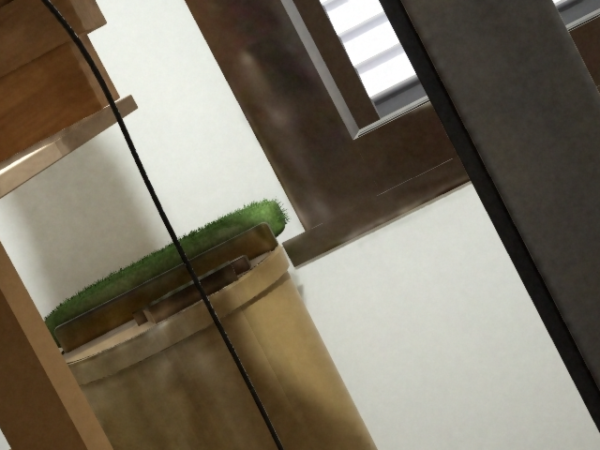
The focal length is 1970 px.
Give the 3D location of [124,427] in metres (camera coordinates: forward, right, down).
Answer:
(2.142, -0.191, 0.221)

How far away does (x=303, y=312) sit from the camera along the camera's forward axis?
220.6cm

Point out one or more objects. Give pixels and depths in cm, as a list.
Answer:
- thin black power cord [277,441]: 155.7 cm

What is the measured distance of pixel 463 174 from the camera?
2325 millimetres

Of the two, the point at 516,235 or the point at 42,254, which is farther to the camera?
the point at 42,254

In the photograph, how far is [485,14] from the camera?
1.447 metres

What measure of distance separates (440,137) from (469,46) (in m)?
0.872

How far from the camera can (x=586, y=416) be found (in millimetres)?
2366

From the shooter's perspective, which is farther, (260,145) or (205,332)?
(260,145)

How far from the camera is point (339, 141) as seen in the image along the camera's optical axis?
7.665ft

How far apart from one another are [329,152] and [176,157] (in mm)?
184

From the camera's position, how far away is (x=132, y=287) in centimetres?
224.2

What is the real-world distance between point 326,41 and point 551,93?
3.197ft

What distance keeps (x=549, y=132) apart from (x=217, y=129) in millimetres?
938

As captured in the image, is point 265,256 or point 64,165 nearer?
point 265,256

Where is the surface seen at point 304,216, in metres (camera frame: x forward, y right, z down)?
(2.358, 0.005, -0.011)

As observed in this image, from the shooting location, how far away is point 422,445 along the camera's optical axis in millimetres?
2395

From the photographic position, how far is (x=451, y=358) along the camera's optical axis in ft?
7.780
